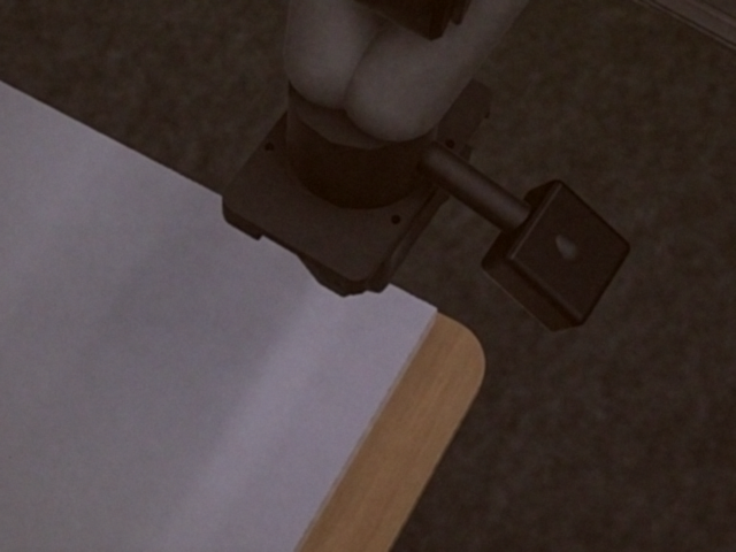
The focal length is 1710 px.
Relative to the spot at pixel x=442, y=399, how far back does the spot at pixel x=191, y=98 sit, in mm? 721
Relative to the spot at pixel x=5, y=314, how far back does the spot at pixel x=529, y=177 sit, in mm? 708
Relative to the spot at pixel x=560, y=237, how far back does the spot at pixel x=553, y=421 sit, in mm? 902
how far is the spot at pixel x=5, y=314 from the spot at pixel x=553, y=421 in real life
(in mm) 724
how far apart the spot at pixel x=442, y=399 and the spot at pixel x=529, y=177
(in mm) 723
